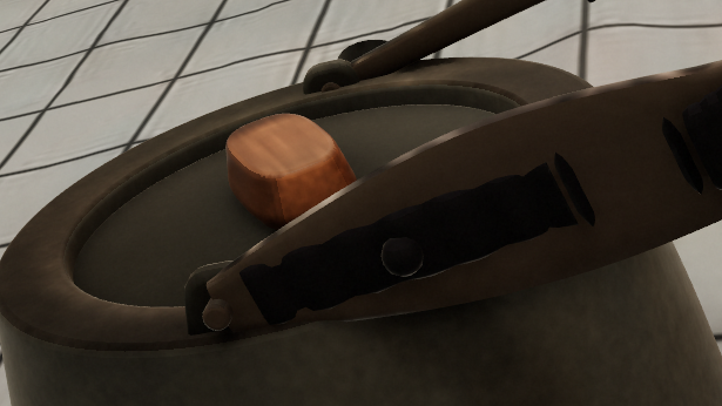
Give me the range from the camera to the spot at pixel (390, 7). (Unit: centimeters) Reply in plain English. It's about 47.1 cm away.
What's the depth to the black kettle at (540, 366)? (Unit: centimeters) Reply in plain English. It's roughly 18.8 cm from the lens.
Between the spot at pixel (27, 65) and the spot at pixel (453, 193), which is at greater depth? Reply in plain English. The farther one is the spot at pixel (27, 65).
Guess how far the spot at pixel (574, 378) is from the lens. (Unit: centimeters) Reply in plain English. About 19.1 cm.
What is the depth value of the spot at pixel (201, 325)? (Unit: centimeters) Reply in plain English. Estimated at 18.4 cm.
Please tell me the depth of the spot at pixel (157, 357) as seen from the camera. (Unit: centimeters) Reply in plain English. It's 18.5 cm away.
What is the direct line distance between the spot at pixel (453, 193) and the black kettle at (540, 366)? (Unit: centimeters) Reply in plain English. Straight line: 2.6 cm.
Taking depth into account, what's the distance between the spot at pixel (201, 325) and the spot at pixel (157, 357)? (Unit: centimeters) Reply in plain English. I'd say 0.6 cm.
